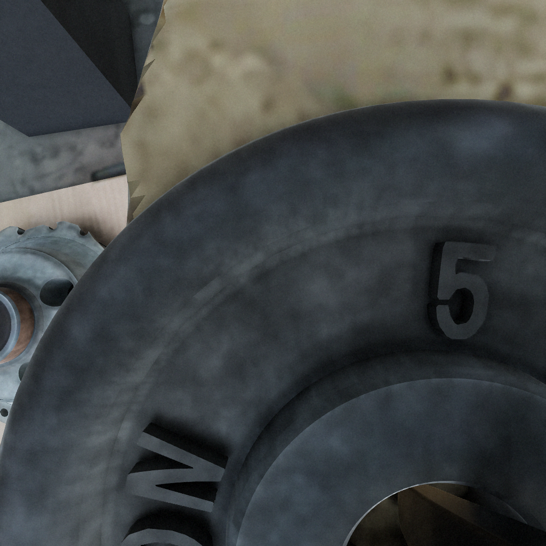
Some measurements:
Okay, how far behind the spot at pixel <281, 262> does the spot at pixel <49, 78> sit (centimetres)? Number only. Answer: 19.9
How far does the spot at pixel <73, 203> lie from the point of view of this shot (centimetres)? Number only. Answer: 30.8
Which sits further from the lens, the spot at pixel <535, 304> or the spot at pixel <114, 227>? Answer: spot at pixel <114, 227>
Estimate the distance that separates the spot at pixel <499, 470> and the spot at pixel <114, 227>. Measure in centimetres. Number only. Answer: 35.3
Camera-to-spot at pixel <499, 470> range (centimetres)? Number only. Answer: 4.3
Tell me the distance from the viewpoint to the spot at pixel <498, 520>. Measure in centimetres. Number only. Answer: 4.2
